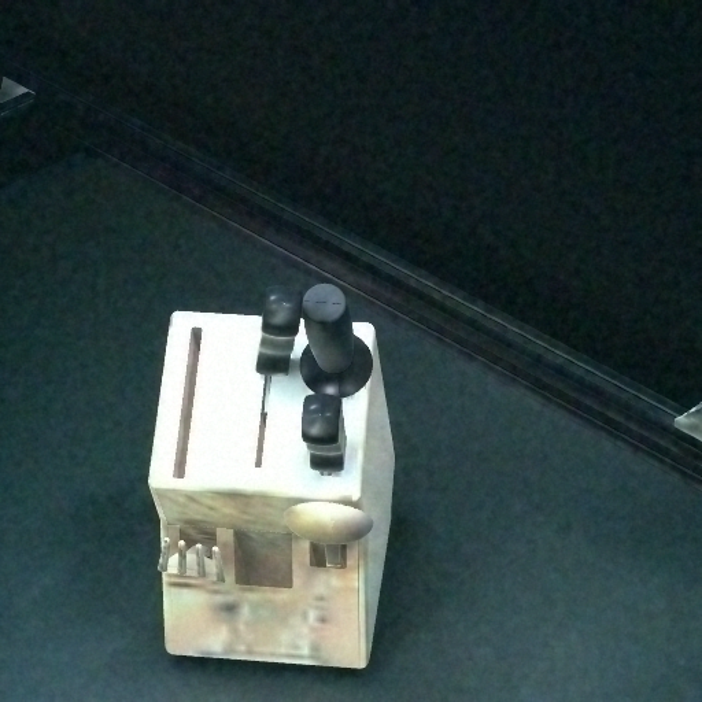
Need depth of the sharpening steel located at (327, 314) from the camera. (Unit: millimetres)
797
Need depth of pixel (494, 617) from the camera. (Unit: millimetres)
936
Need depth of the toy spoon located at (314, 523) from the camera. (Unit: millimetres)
834
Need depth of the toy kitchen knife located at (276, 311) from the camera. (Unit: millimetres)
798
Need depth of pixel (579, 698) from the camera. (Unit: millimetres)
900
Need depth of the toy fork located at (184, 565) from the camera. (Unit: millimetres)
835
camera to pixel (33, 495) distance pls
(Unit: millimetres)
997
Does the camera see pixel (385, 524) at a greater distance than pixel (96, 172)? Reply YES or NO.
NO.
